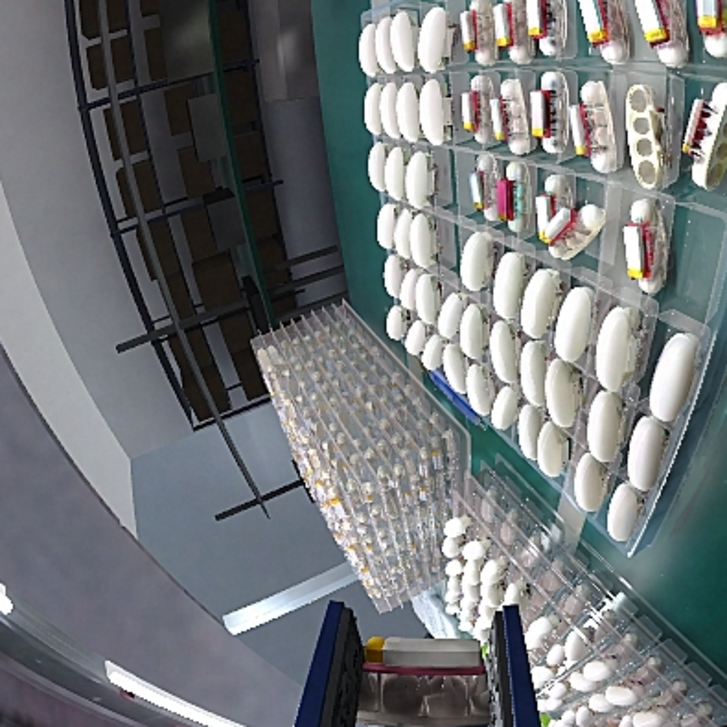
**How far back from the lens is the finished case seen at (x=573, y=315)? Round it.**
Approximately 11 in

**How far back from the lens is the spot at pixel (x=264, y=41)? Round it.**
Approximately 56 in

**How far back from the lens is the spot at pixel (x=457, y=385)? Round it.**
Approximately 20 in

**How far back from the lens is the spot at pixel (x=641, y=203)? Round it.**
Approximately 9 in

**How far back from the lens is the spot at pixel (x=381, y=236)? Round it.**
Approximately 21 in

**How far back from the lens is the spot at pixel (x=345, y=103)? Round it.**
Approximately 23 in

